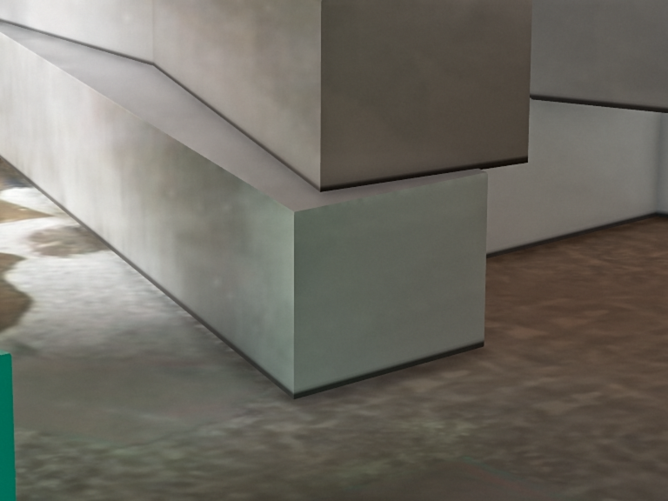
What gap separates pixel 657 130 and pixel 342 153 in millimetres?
216

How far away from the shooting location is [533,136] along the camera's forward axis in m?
0.76

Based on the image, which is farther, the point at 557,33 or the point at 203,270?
the point at 557,33

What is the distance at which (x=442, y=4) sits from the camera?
629 mm

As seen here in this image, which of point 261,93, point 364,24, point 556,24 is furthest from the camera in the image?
point 556,24

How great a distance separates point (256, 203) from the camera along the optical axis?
62.2 cm

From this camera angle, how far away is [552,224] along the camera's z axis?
2.539 feet

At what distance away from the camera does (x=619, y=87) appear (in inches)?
29.08

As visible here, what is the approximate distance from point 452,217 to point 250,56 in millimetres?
86

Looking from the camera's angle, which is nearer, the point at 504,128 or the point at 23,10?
the point at 504,128

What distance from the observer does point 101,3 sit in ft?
2.74

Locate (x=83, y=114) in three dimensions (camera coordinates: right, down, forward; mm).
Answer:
(-86, -47, 780)

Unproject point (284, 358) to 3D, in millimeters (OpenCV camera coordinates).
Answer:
(-13, 29, 612)

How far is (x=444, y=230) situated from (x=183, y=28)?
6.45 inches

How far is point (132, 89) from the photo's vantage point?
766mm

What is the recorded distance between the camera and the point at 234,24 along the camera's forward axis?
0.70 meters

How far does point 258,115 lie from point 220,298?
0.188 feet

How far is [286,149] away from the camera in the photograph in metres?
0.65

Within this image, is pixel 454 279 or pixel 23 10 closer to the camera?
pixel 454 279

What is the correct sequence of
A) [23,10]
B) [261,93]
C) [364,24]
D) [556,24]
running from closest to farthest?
[364,24]
[261,93]
[556,24]
[23,10]

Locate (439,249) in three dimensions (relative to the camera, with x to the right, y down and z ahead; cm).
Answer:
(2.9, 0.0, 63.6)

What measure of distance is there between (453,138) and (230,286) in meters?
0.08

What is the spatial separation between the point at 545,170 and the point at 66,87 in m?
0.17
